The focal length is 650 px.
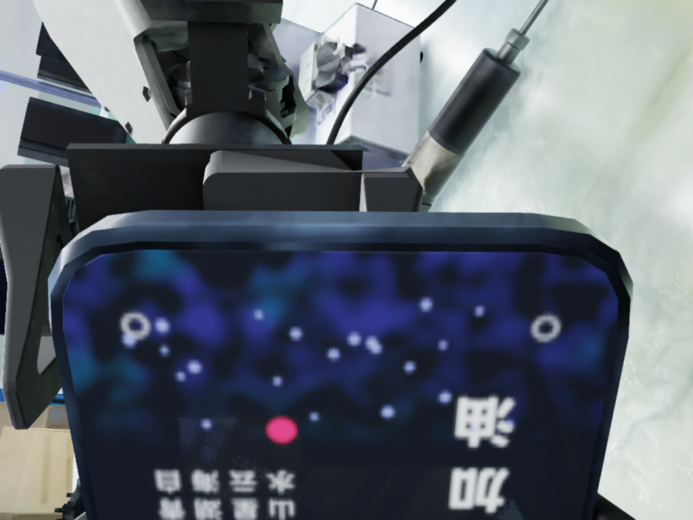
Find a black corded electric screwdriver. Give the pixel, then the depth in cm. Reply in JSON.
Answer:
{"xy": [467, 103], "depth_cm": 44.8}

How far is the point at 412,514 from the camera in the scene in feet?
0.309

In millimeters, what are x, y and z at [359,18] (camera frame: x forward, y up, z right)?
(533, 198, 10)

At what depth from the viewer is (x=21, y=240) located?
177 mm

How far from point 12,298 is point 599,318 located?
0.471 ft

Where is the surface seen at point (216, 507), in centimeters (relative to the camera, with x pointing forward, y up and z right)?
(9.4, -3.6, -1.9)

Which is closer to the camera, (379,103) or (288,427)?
(288,427)

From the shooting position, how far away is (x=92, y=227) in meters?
0.082

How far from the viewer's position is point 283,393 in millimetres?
86

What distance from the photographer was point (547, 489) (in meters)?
0.093

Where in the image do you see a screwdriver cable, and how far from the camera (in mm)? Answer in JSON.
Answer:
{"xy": [359, 87], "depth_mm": 482}

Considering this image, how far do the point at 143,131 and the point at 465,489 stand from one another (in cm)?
27.8

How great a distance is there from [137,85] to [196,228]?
26.3 centimetres

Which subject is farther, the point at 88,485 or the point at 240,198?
the point at 240,198

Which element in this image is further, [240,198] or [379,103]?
[379,103]

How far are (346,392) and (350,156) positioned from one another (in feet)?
0.519

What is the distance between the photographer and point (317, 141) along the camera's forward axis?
541mm

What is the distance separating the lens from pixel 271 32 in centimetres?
36.3

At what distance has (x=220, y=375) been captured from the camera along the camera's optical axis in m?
0.085
